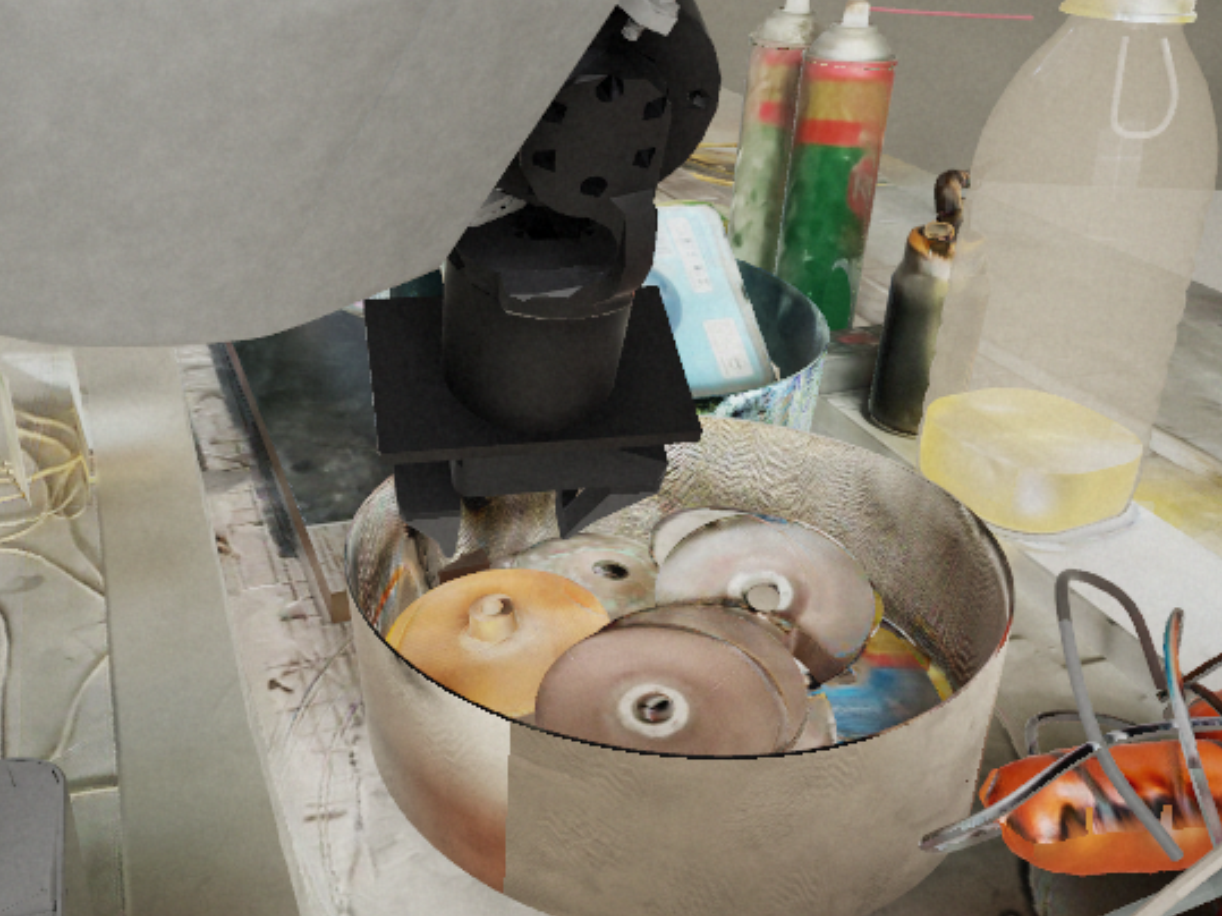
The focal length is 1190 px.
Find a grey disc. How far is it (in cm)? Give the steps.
Location: (812, 579)
Endpoints: (680, 541), (872, 631)
Size in the image = √((872 − 680)² + (631 − 541)²) = 212 px
Actual size ≈ 10.1 cm
Depth = focal length × actual size / size in the image = 1190 × 10.1 / 212 = 56.7 cm
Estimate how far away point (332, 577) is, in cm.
60.7
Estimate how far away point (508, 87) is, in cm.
22.2
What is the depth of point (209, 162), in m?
0.18
